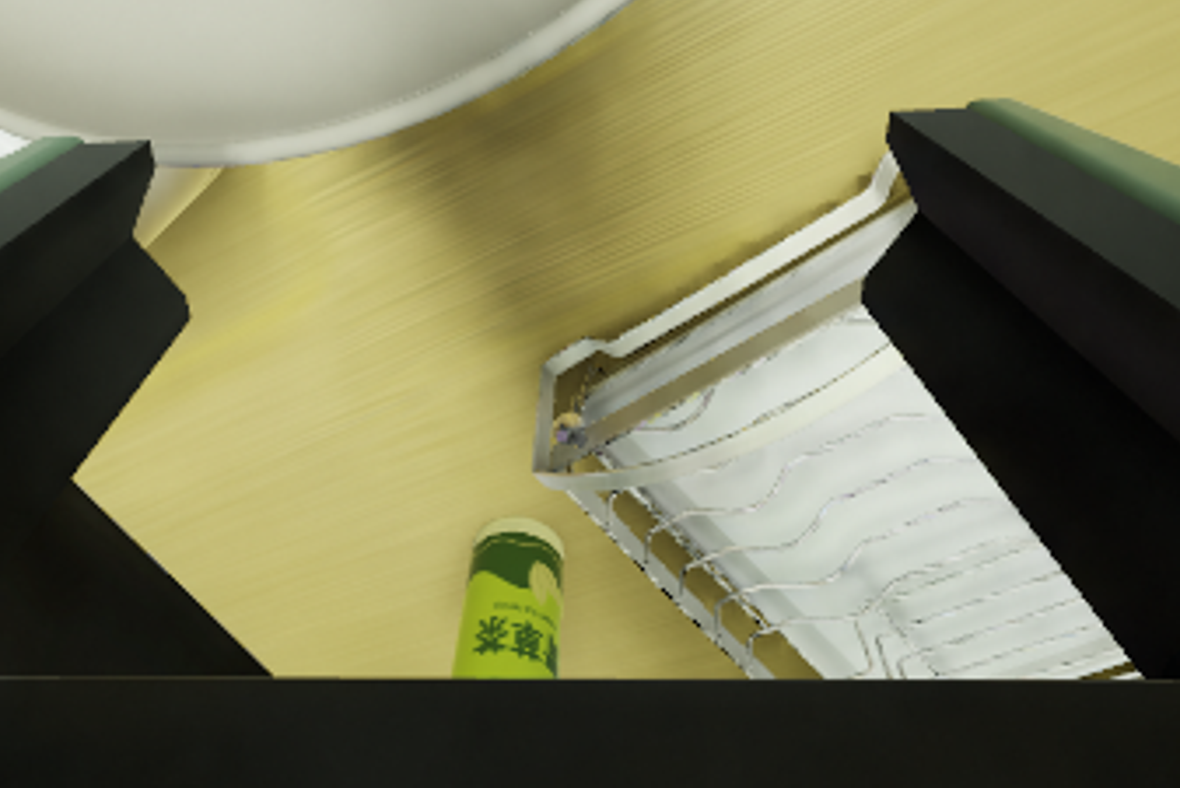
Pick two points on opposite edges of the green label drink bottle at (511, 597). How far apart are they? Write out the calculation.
Actual size ~ 6.1 cm
Edges: (465, 595), (563, 600)
Apparent size = sqrt((563 - 465)**2 + (600 - 595)**2) = 98 px
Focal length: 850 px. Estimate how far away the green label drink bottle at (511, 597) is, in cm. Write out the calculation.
Distance from the camera = focal length * actual size / apparent size = 850 * 6.1 / 98 = 52.9 cm
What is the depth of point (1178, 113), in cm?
39.1
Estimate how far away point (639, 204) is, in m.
0.445
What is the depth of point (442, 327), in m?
0.500
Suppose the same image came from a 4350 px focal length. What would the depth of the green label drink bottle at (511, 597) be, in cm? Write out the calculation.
Distance from the camera = focal length * actual size / apparent size = 4350 * 6.1 / 98 = 270.8 cm
